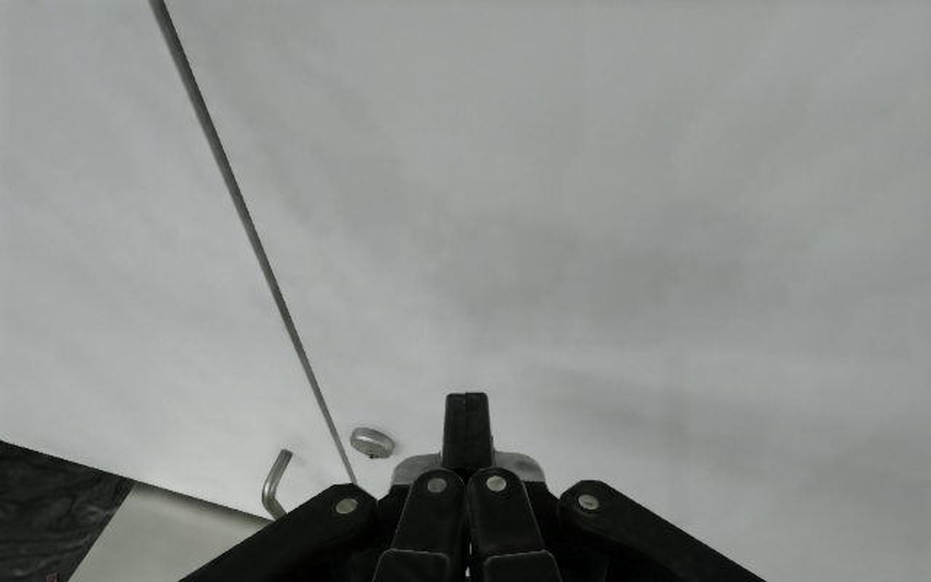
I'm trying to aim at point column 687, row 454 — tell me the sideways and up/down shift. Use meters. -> 0.086m to the right and 0.036m down in the end effector's frame.
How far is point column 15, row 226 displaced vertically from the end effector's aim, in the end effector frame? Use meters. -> Nudge it 0.047m up.
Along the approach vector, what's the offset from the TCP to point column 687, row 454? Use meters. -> Looks like 0.032m.
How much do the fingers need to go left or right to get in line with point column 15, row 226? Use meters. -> It's 0.177m to the left.
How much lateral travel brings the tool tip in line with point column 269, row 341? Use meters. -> 0.083m to the left, roughly.
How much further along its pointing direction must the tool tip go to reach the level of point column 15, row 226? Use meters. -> Point column 15, row 226: 0.063m.
